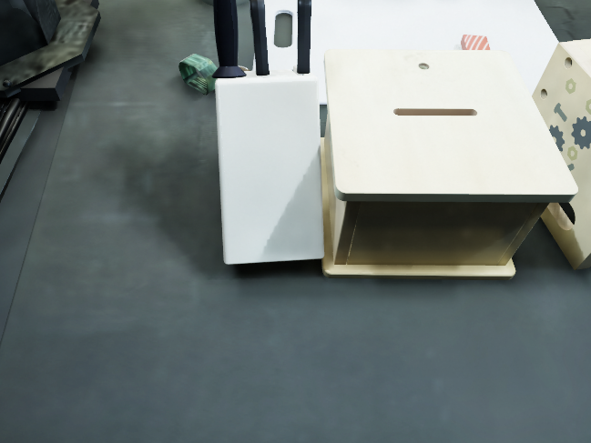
How far is the toy kitchen knife at pixel x=255, y=15 from me, looking through this camera? (Unit: cm)
Estimated at 31.6 cm.
Given pixel x=13, y=13 and pixel x=265, y=113, return the one farther from the camera.
It's pixel x=13, y=13.
If you measured straight from the toy kitchen knife at pixel x=255, y=15 to pixel x=354, y=313 with a ruler, what would you get? (Unit: cm)
approx 22.5 cm
what depth is the wooden box at pixel x=456, y=166 at
(Unit: cm)
That's 31.8 cm.
How far back is pixel x=1, y=32 relative to pixel x=354, y=313, as seen by the camera? (Unit: cm)
by 7.9 cm
Looking at this photo, is pixel x=559, y=338 or pixel x=217, y=16 farther from where the picture was taken?
Pixel x=559, y=338 is farther.
Could you estimate how far pixel x=356, y=391 is from the camera? (Unit: cm)
Around 34.3 cm.
